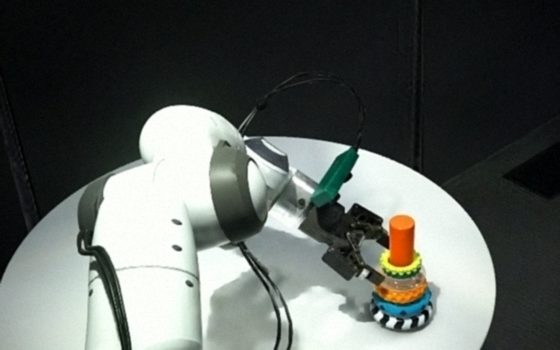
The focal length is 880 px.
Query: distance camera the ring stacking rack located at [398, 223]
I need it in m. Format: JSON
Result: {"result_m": 1.41}
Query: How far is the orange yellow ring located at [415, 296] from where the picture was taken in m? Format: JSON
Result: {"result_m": 1.45}
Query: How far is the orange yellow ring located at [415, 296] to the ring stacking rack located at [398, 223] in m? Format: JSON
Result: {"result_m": 0.13}
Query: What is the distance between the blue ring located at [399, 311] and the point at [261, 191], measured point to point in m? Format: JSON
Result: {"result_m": 0.58}
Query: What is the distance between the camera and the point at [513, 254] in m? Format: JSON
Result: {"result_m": 3.26}
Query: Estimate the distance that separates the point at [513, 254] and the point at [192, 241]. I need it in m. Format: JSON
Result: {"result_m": 2.58}
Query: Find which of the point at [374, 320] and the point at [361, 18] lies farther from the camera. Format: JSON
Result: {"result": "point at [361, 18]"}
